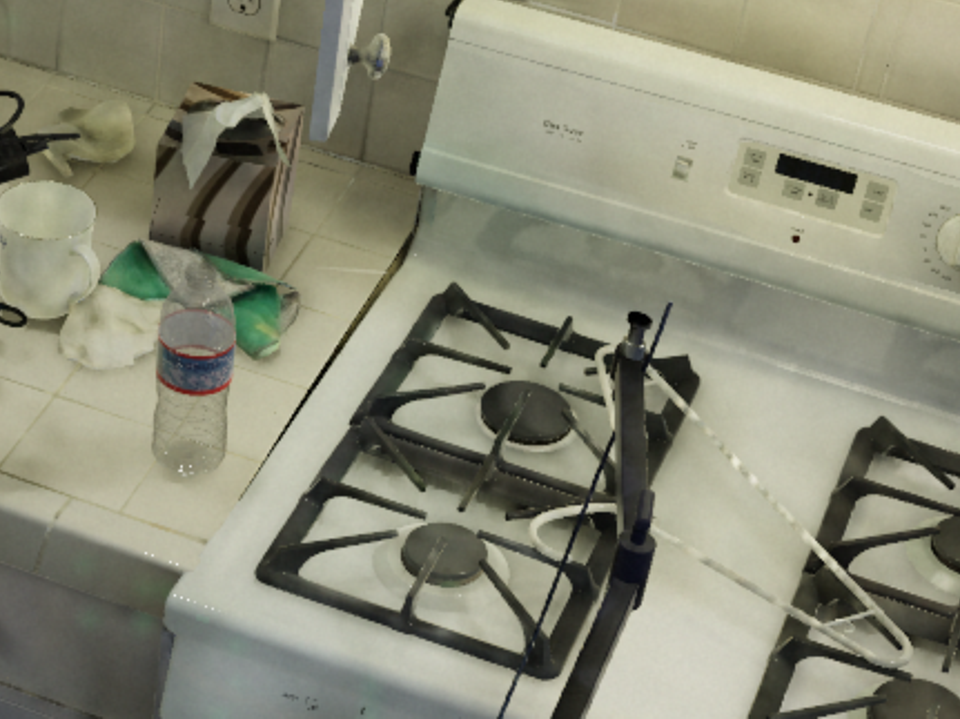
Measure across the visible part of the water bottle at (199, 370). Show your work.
Physical size: about 6.3 cm
Edge pixels: (156, 368), (233, 372)
Size in pixels = sqrt((233 - 156)^2 + (372 - 368)^2) = 77 px
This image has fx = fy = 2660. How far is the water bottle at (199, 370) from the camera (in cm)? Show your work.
Depth = focal length * physical size / size in pixels = 2660 * 6.3 / 77 = 217.6 cm
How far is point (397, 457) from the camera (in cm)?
222.3
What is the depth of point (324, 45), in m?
1.764
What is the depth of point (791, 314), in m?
2.412
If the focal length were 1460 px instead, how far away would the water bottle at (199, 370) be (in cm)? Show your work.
Depth = focal length * physical size / size in pixels = 1460 * 6.3 / 77 = 119.5 cm
